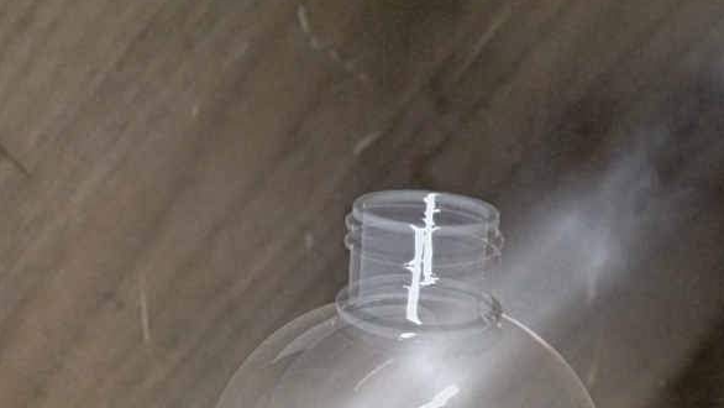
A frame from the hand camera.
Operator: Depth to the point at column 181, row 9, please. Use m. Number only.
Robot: 0.187
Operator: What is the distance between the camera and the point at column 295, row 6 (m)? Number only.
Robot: 0.181
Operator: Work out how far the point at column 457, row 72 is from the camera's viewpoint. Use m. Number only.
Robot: 0.176
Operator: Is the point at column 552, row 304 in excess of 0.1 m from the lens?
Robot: yes
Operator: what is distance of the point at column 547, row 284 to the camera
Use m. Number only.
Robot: 0.181
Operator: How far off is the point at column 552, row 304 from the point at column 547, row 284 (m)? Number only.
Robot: 0.004
